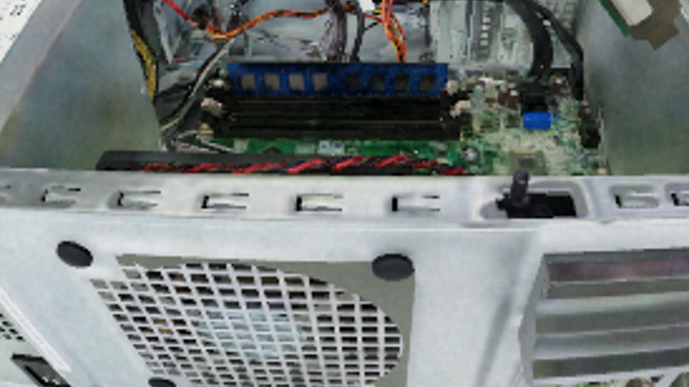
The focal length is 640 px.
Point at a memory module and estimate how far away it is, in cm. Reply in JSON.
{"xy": [391, 76], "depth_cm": 38.4}
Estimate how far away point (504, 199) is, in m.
0.15
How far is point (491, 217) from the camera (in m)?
0.14
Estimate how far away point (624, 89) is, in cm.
34.9
